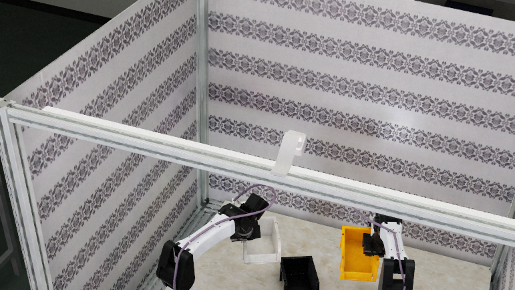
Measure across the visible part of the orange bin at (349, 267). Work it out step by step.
Actual size: about 18.2 cm
Opposite edges: (359, 227), (359, 280)
Size in the image = 280 - 227 = 53 px
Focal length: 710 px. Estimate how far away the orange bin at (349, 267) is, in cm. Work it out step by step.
Depth = focal length * actual size / size in the image = 710 * 18.2 / 53 = 243.8 cm
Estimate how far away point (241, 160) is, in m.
1.42
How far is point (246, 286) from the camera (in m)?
2.50
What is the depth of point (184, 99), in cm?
247.3
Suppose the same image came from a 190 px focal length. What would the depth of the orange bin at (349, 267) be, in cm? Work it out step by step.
Depth = focal length * actual size / size in the image = 190 * 18.2 / 53 = 65.2 cm
